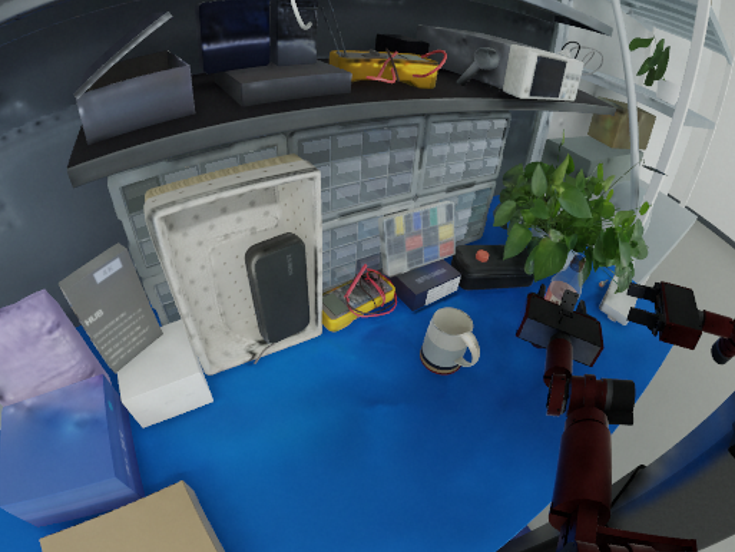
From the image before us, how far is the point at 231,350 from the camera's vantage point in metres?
0.664

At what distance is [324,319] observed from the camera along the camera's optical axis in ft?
2.384

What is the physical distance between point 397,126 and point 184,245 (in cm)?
43.4

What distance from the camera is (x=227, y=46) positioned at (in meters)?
0.412

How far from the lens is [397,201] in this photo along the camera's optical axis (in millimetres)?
767

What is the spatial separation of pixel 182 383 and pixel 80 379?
0.202 meters

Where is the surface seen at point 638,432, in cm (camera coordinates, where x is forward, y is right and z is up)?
(134.4, 132.2, -73.3)

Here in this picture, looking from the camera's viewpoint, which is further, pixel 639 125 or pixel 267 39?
pixel 639 125

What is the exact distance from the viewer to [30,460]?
0.337 metres

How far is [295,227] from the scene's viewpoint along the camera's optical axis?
0.625 metres

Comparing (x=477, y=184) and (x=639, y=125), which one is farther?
(x=639, y=125)

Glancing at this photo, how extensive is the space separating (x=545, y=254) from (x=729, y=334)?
1.546ft

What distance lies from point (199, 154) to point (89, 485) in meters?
0.505

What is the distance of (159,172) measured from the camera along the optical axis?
46.3cm

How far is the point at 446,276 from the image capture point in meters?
0.822

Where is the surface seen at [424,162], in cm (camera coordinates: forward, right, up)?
(74.6, 12.2, 23.7)

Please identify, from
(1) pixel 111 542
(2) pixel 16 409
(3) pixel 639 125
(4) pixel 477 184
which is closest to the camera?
(1) pixel 111 542
